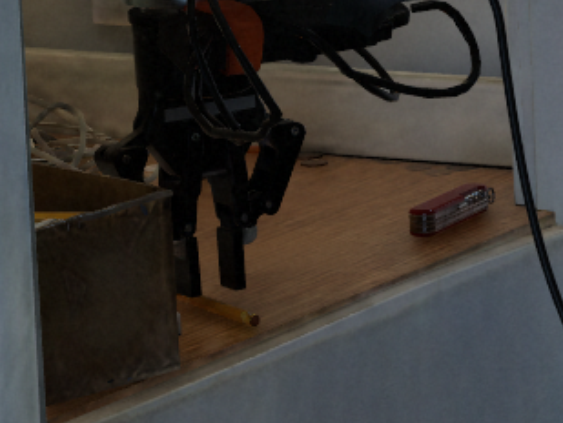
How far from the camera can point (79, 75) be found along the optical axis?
12.040ft

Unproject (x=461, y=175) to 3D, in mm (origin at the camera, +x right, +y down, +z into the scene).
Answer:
(123, -24, 3476)

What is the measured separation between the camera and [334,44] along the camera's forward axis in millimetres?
3027

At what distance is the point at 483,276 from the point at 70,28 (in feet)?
1.810

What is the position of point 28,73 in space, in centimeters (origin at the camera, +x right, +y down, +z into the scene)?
(-18.3, -10.0, 369.4)

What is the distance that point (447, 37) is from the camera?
351.3cm

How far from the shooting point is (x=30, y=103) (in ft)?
12.135

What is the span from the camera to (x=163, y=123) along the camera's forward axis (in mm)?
3076

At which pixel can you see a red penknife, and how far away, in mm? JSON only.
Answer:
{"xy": [469, 196], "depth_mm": 3333}

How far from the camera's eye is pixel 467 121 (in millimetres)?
3500

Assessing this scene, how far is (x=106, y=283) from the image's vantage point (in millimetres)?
2926

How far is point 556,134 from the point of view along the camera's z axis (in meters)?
3.336
